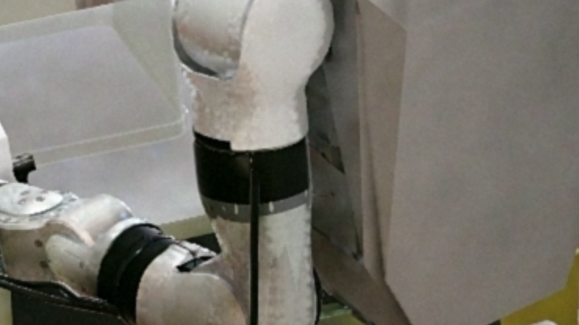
how far away is the spot at pixel (246, 114) from the camera in this shot
about 246 centimeters

If I'm looking through this camera, how far away is the spot at pixel (532, 167)?
about 260 centimeters

In this picture, how far from the camera is the spot at pixel (305, 171)?
about 249 centimeters

I'd like the distance from the camera to the spot at pixel (402, 91).
about 249 centimeters

The spot at pixel (391, 117) and the spot at pixel (578, 263): which of them is farther from the lens?
the spot at pixel (578, 263)

How far away does the spot at pixel (127, 274) sit from the point where this was shot?
about 258 centimeters

Measure the spot at pixel (246, 114) to the spot at pixel (578, 263), straight line.
about 77 centimeters

